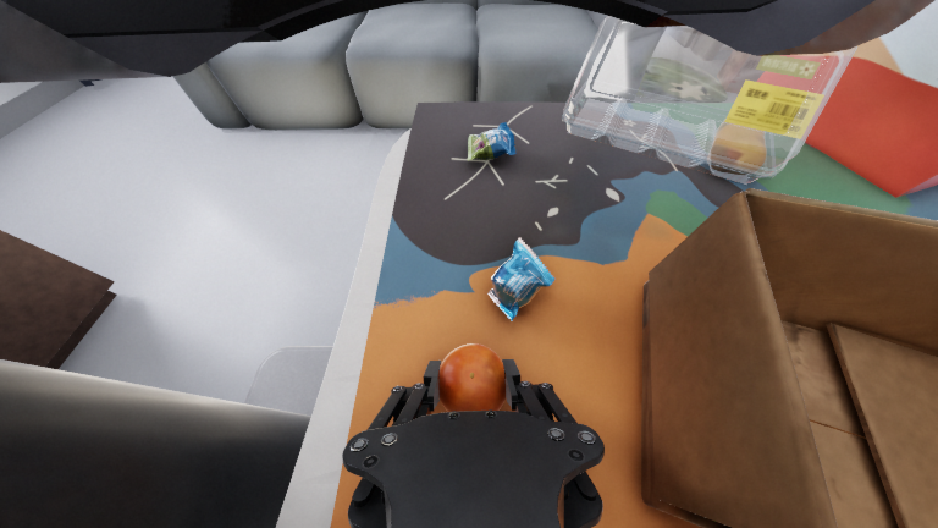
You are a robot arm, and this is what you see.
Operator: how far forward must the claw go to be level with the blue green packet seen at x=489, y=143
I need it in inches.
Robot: Roughly 6 in ahead of the tips.
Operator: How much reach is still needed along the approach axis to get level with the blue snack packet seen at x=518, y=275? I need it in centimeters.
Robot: Approximately 3 cm.
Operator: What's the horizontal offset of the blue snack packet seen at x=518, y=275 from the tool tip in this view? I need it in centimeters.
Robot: 3 cm right or so.
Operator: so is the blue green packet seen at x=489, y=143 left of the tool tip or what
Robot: no
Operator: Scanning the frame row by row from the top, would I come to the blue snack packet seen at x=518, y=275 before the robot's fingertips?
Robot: Yes.
